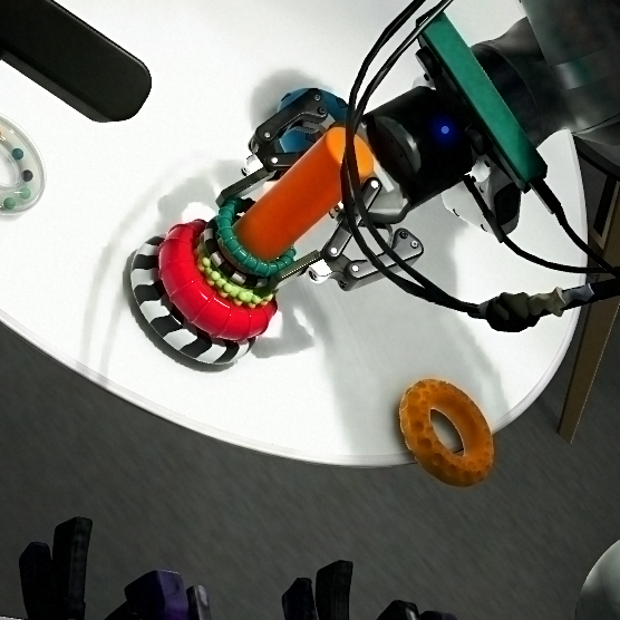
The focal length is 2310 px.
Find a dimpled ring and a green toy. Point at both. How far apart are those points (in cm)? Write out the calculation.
Dimpled ring: pixel (443, 394), depth ≈ 173.9 cm
Green toy: pixel (223, 212), depth ≈ 157.6 cm
Gap in the image plane ≈ 21.2 cm
Depth gap = 173.9 − 157.6 = 16.3 cm
Total distance = √(gap in the image plane² + depth gap²) = √(21.2² + 16.3²) = 26.7 cm
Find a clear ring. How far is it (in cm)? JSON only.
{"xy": [31, 194], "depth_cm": 156.8}
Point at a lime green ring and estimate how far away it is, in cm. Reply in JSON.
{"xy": [213, 275], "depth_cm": 157.3}
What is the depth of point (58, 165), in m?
1.636
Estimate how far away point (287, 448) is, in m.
1.627
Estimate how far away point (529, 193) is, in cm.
200.5
